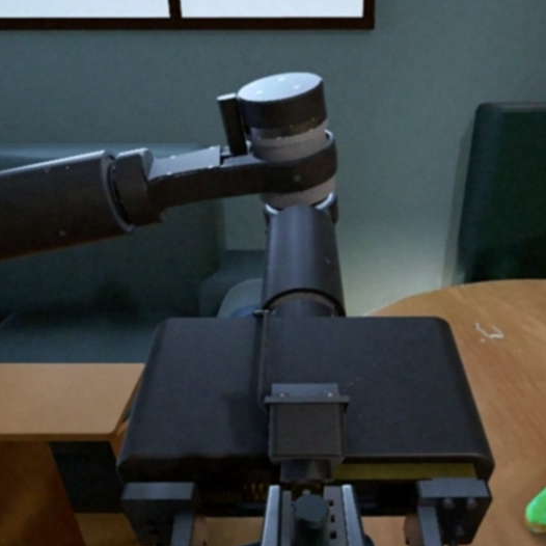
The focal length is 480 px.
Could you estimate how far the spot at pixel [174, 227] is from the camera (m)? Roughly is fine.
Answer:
1.50 m.
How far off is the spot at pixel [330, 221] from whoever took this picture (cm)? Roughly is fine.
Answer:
32 cm.
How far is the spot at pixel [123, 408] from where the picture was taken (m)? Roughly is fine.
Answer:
0.95 m.
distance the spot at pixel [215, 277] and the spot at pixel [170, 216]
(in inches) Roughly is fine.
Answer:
9 in.
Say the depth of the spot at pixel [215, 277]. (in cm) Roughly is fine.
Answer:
156 cm.
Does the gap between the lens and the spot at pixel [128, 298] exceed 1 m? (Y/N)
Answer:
Y.
